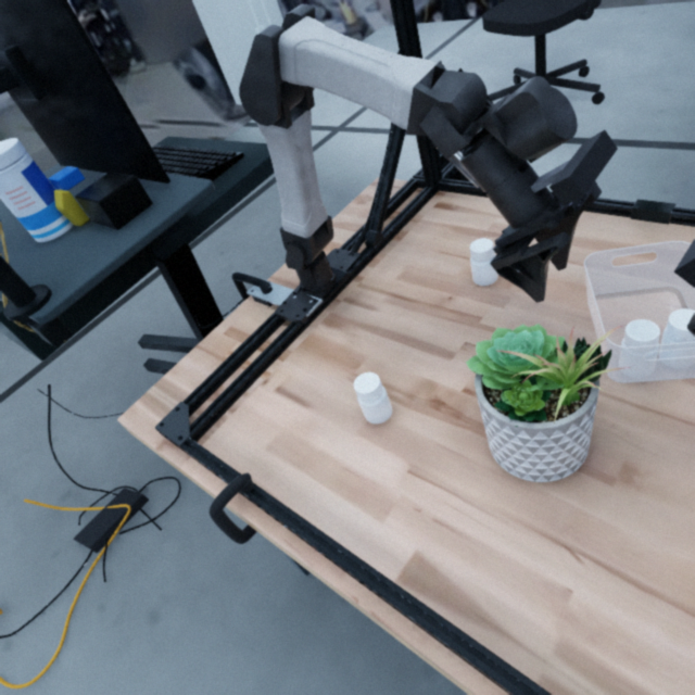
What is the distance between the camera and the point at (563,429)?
about 54.0 centimetres
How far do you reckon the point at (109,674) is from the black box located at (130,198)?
about 122.7 centimetres
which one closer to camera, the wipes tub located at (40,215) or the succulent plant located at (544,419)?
the succulent plant
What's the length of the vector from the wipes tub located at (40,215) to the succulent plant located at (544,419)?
about 109.8 centimetres
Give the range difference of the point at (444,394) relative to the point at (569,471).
about 13.8 centimetres
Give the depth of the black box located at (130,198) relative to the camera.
about 108.8 centimetres
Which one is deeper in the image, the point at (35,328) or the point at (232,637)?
the point at (232,637)
